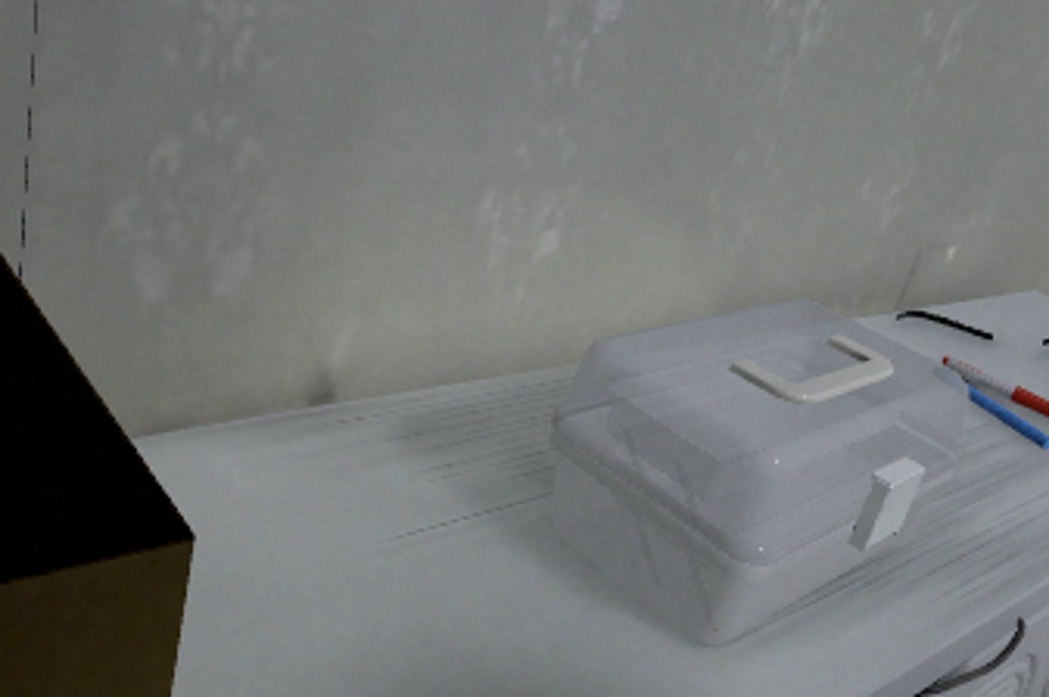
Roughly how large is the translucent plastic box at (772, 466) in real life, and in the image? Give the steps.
Physical size ≈ 19.2 cm
Endpoints: (612, 336), (877, 551)
Size in pixels = √((877 − 612)² + (551 − 336)²) = 341 px
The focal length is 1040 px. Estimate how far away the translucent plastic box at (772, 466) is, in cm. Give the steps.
Depth = focal length × physical size / size in pixels = 1040 × 19.2 / 341 = 58.6 cm
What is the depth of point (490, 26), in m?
0.67
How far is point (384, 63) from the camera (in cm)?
62.6
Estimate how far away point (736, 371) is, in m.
0.58
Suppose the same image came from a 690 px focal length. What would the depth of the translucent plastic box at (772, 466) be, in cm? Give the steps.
Depth = focal length × physical size / size in pixels = 690 × 19.2 / 341 = 38.9 cm
